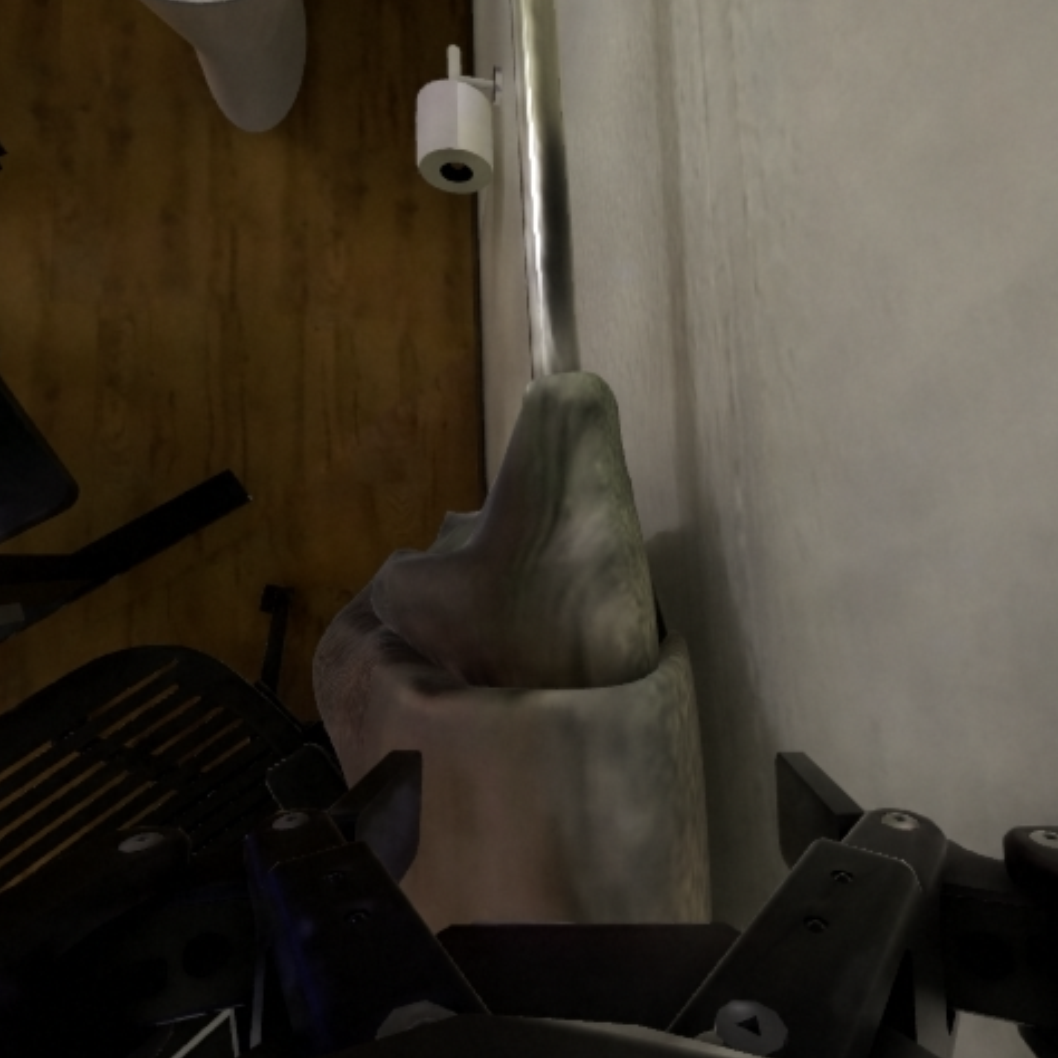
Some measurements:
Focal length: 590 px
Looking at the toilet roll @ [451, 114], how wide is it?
roughly 10.2 cm

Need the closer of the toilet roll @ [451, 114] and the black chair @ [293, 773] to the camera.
the black chair

